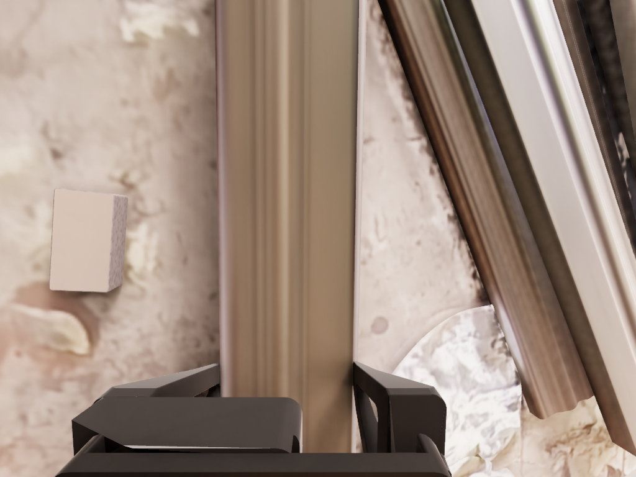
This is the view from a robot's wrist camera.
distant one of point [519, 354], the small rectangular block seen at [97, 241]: Point [519, 354]
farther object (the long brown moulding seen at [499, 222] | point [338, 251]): The long brown moulding seen at [499, 222]
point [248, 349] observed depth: 162 mm
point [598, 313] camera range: 235 mm
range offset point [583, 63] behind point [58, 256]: 78 mm
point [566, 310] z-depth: 247 mm
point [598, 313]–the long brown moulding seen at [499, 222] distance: 106 mm
